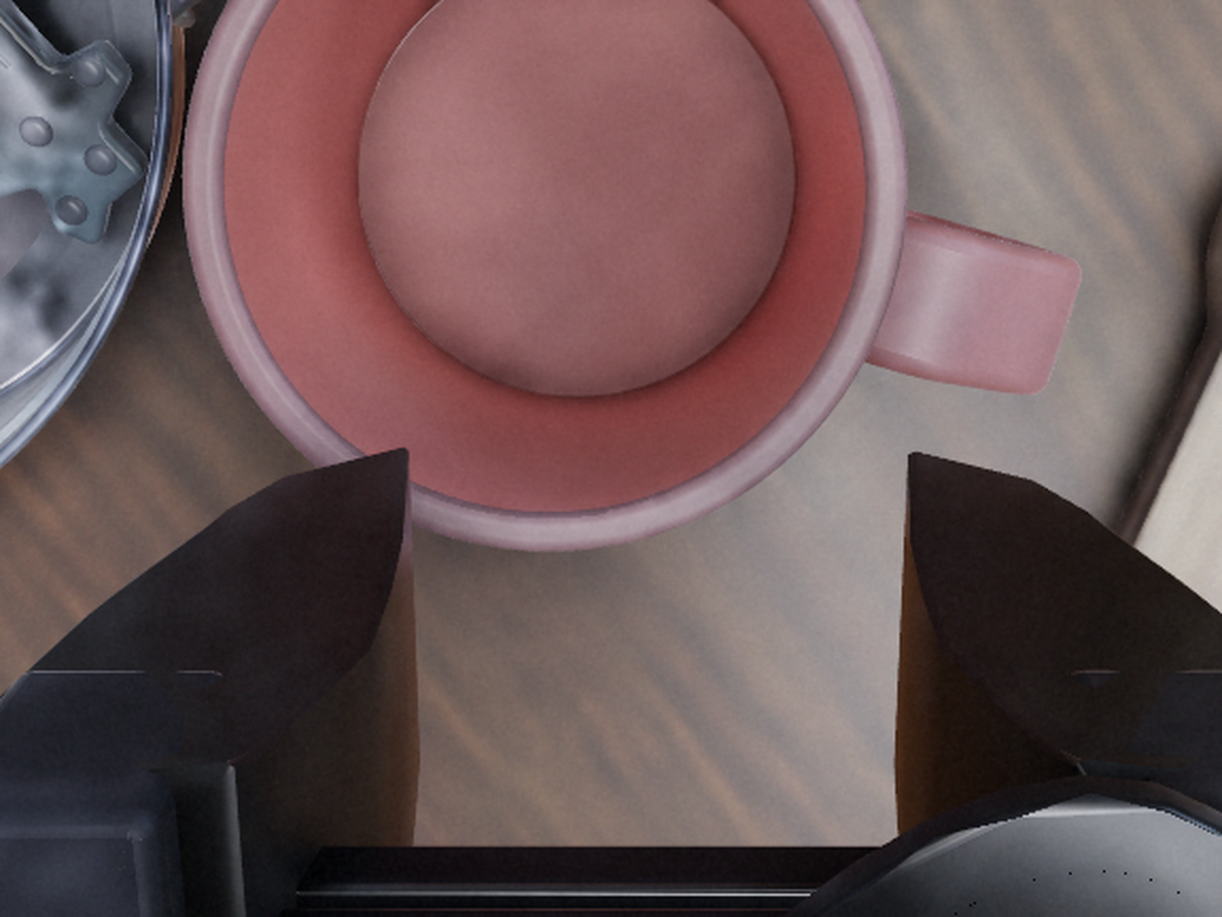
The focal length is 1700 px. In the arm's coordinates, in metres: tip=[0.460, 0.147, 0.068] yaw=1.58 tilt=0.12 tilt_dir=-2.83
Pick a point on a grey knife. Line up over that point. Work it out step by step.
Grey knife: at (54, 126)
Spot straight below the gripper: (662, 455)
Error right in the image ≈ -0.061 m
Error up in the image ≈ 0.036 m
Image right, in the arm's axes = (cos(yaw), sin(yaw)) = (cos(1.58), sin(1.58)) = (-0.009, 1.000)
Image up, in the arm's axes = (-sin(yaw), cos(yaw)) = (-1.000, -0.009)
Move = error right × image right + error up × image up = -0.061 × (-0.009, 1.000) + 0.036 × (-1.000, -0.009) = (-0.035, -0.061) m
Target = tip + move = (0.460, 0.147) + (-0.035, -0.061) = (0.425, 0.086) m
Length of the move = √((-0.035)² + (-0.061)²) = 0.070 m
Lined up before moving (within 0.02 m)? 0.070 ≥ 0.02, so no
